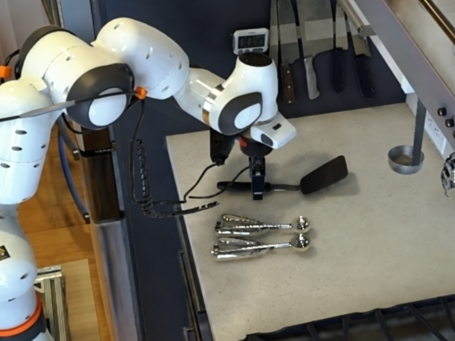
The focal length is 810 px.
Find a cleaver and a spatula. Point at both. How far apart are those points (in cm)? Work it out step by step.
Cleaver: pixel (309, 10), depth: about 185.3 cm
Spatula: pixel (324, 176), depth: about 182.6 cm
Gap across the image: about 38.1 cm
Depth gap = 185.3 - 182.6 = 2.7 cm
Straight-line distance = sqrt(gap across the image^2 + depth gap^2) = sqrt(38.1^2 + 2.7^2) = 38.2 cm
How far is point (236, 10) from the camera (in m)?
1.827
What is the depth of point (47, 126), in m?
1.271
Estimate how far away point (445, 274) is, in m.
1.642
